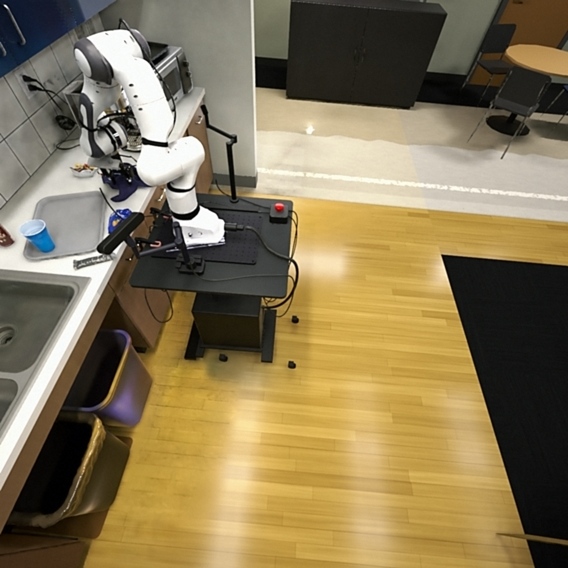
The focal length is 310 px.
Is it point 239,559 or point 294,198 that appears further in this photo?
point 294,198

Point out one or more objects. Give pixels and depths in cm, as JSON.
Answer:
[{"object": "blue plastic cup", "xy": [44, 242], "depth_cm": 127.1}]

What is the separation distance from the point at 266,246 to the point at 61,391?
946mm

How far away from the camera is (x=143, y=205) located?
1545mm

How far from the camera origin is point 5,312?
1286mm

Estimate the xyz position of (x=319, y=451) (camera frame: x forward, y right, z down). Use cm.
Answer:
(169.1, 19.2, 91.6)

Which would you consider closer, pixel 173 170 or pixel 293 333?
pixel 173 170

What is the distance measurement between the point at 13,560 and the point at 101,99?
59.50 inches

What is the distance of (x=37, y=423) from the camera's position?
1015 mm

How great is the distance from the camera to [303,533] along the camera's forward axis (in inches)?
58.35

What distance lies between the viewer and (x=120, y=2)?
195.7 centimetres

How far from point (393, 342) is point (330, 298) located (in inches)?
20.64

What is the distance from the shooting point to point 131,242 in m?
0.936

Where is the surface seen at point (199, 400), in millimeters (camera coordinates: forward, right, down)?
(1819, -499, 681)

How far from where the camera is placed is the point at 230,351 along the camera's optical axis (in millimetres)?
2007

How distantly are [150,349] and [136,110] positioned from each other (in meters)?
1.464

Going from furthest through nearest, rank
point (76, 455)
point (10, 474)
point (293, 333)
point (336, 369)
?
point (293, 333) → point (336, 369) → point (76, 455) → point (10, 474)

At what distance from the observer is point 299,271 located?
7.959ft
